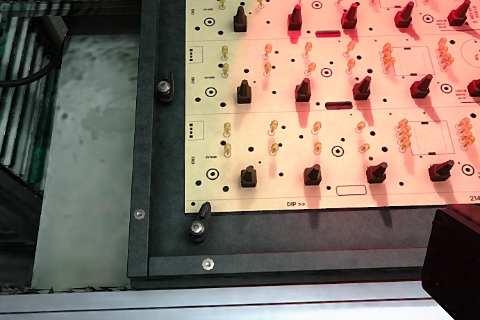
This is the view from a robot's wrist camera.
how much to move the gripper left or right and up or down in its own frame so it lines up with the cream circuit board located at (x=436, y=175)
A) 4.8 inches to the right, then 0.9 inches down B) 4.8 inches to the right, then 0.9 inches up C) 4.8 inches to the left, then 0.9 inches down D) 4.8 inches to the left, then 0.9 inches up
A)
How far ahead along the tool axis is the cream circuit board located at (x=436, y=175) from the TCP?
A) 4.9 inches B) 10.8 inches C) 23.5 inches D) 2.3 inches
A)
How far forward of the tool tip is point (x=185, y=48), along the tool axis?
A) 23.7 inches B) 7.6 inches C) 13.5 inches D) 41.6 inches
B)
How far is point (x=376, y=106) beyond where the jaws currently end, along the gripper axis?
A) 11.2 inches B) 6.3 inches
B)
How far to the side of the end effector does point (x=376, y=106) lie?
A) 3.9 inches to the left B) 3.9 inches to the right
B)
